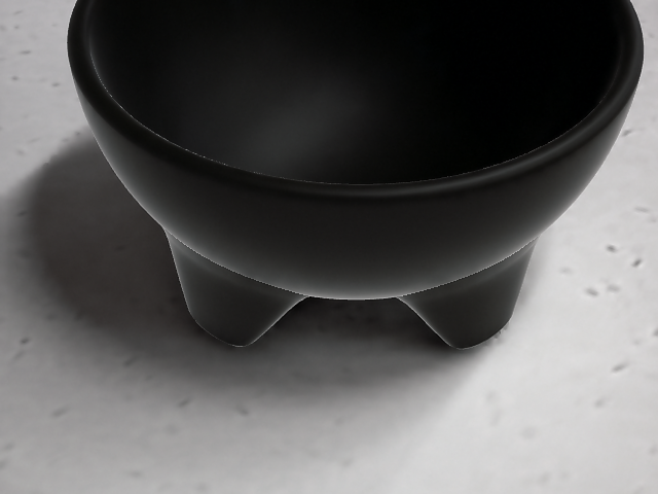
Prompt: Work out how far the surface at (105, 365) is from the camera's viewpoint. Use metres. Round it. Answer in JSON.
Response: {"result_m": 0.35}

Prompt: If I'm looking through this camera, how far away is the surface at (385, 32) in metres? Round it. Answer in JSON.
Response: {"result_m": 0.40}

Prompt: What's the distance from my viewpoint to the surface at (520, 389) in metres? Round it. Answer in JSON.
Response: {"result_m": 0.35}

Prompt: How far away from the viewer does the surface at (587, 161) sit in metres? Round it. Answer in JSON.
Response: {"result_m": 0.32}

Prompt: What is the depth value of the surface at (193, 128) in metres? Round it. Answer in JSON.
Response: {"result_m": 0.38}

